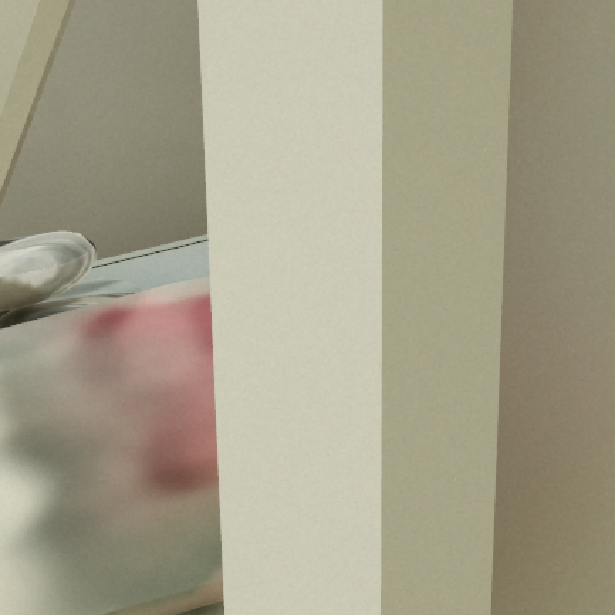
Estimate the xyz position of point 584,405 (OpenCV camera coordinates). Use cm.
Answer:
(6.2, 2.2, 28.5)

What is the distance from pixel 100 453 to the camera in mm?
388

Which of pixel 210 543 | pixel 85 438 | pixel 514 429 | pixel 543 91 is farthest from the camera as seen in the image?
pixel 85 438

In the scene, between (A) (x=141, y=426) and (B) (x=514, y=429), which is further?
(A) (x=141, y=426)

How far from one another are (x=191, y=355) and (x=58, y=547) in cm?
13.3

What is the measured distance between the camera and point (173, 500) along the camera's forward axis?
0.363m

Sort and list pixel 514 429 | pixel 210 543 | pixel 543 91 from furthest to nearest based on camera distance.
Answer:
pixel 210 543 > pixel 514 429 > pixel 543 91

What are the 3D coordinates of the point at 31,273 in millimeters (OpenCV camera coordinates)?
(-110, -14, 509)

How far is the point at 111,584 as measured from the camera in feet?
1.059

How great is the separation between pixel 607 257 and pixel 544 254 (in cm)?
2.2

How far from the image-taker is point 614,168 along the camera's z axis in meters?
0.270

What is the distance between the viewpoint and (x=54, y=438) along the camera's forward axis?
1.304ft

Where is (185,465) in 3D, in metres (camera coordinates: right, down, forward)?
(-0.037, 0.047, 0.383)

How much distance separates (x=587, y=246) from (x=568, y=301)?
0.041ft

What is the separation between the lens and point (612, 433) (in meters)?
0.296

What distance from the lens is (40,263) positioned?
0.514 meters

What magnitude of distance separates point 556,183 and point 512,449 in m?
0.058

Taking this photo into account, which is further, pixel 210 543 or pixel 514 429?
pixel 210 543

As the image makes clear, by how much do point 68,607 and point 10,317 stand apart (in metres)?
0.221

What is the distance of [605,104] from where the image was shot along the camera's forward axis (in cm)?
26.3

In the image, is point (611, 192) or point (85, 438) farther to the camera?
point (85, 438)

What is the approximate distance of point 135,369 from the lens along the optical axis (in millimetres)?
448

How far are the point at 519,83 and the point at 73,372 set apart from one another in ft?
0.801
